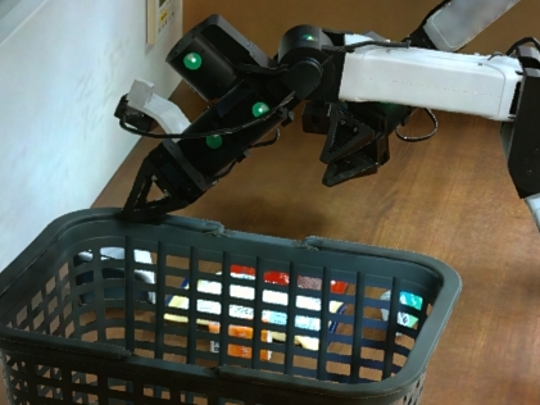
How much farther off is the spot at pixel (x=81, y=23) than the spot at pixel (x=122, y=383)?
0.49 meters.
How far does the spot at pixel (x=208, y=372) lie from the point of view of this shot?
1.66 meters.
Is the distance from the camera to the grey plastic basket at (x=286, y=392) smaller than the distance from the camera to the spot at pixel (x=529, y=214)? (yes/no)
Yes.
Which object lies further away from the lens, the spot at pixel (x=495, y=12) or the spot at pixel (x=9, y=273)?
The spot at pixel (x=495, y=12).
Camera-to-spot at pixel (x=489, y=354) range?
2.27 meters.
Give an estimate of the distance between the grey plastic basket at (x=286, y=392) and the spot at pixel (x=495, y=12).
0.96 meters.
